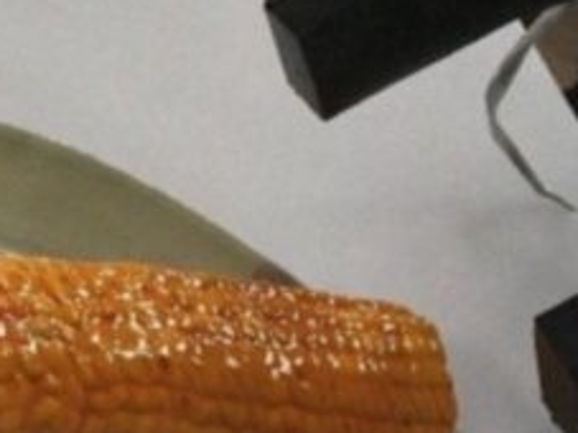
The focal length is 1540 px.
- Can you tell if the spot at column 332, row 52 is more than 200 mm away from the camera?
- yep
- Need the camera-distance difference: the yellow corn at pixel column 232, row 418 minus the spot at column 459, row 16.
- around -44 mm
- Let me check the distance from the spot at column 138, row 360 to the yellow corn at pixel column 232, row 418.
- around 21 mm
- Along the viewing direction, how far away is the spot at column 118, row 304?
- around 236 mm
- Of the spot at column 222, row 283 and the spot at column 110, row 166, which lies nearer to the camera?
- the spot at column 222, row 283
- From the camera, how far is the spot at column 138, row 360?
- around 231 mm
